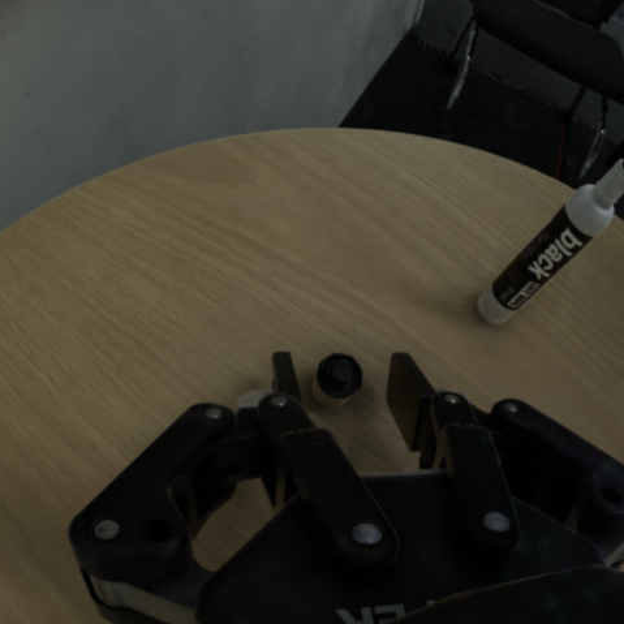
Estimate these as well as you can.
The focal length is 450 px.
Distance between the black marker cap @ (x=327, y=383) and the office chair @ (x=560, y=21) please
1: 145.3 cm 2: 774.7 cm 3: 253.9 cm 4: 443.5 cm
1
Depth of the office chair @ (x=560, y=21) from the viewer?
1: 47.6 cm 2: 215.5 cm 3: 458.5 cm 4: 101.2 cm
4
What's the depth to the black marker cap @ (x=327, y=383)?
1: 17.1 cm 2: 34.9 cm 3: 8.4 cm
1
